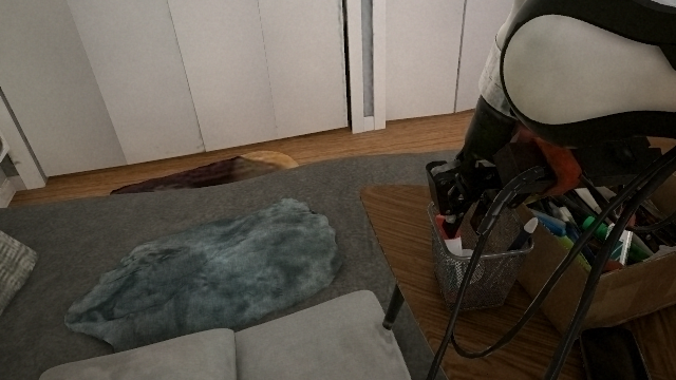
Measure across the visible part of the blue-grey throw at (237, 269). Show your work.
Actual size: about 67.4 cm
Edges: (64, 323), (334, 240)
Size in pixels = sqrt((334 - 64)^2 + (323 - 240)^2) = 282 px
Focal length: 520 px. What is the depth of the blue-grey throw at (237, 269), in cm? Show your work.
Distance from the camera = focal length * actual size / size in pixels = 520 * 67.4 / 282 = 124.3 cm
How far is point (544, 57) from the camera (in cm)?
29.1
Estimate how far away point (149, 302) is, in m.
1.243
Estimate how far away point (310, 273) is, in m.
1.291
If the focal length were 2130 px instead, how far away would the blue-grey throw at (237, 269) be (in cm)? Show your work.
Distance from the camera = focal length * actual size / size in pixels = 2130 * 67.4 / 282 = 509.1 cm
